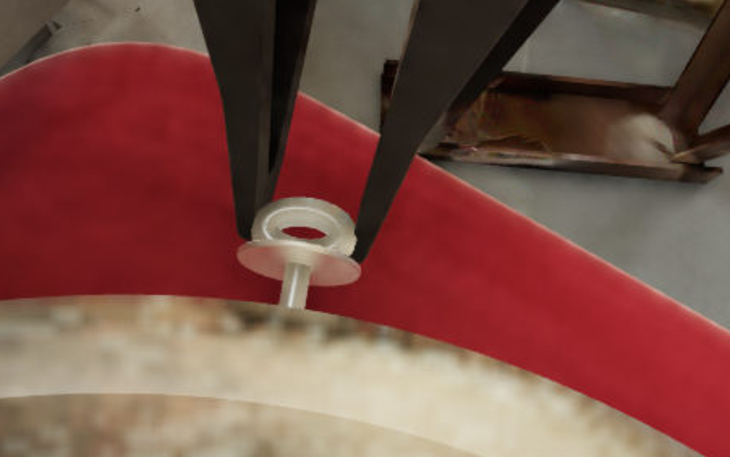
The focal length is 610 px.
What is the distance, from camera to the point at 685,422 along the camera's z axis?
19.5 centimetres

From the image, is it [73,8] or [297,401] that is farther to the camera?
[73,8]

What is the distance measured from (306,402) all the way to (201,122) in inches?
5.80

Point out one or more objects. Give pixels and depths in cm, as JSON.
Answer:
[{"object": "small off-white ring peg", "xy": [306, 266], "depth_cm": 13.0}]

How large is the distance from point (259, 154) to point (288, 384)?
0.055m

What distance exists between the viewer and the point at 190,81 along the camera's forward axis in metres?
0.216

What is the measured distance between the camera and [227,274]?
7.36 inches

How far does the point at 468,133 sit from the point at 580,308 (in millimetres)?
539

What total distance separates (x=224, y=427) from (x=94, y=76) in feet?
0.558

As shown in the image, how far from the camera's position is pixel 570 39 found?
80.3 cm

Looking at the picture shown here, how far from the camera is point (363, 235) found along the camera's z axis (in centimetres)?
13.2

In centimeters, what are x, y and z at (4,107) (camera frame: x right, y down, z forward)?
(-12.2, -4.1, 19.5)

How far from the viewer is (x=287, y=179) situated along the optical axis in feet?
0.668

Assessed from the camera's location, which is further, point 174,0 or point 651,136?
point 651,136

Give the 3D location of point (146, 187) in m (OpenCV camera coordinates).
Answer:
(-0.071, -0.013, 0.192)

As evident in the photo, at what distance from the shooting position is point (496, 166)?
0.723m

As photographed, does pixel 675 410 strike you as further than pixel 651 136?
No

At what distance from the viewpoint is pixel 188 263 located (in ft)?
0.610
